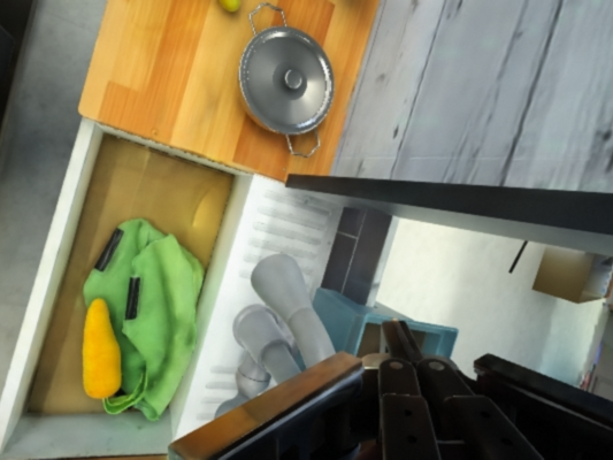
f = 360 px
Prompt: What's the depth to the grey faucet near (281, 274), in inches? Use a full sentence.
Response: The estimated depth of the grey faucet near (281, 274) from the camera is 9.7 in.

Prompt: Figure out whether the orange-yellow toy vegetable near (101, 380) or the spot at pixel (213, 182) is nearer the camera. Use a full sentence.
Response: Looking at the spot at pixel (213, 182) and the orange-yellow toy vegetable near (101, 380), what sits nearer the lens is the orange-yellow toy vegetable near (101, 380).

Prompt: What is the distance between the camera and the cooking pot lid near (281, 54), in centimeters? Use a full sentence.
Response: Along the camera's viewing axis, the cooking pot lid near (281, 54) is 34.2 cm out.

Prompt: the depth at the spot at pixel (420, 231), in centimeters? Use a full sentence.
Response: The distance between the lens and the spot at pixel (420, 231) is 121.2 cm.

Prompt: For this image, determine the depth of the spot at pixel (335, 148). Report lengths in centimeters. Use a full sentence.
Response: The camera is separated from the spot at pixel (335, 148) by 41.3 cm.

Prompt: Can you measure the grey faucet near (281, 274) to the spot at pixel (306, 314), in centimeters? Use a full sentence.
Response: Between the grey faucet near (281, 274) and the spot at pixel (306, 314), the distance is 3.8 cm.

